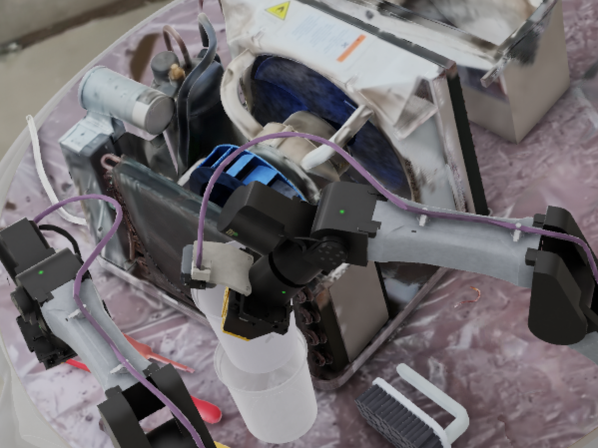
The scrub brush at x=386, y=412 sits 3.24 m from the camera.
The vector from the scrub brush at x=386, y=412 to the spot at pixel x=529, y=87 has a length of 0.52 m.
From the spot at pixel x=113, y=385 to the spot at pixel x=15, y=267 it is 0.26 m.
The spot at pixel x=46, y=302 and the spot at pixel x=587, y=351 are 0.59 m apart.
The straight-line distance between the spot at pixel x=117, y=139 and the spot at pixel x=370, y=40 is 0.35 m.
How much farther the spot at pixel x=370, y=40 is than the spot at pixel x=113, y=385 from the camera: 0.46 m.
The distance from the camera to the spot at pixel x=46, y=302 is 2.94 m.
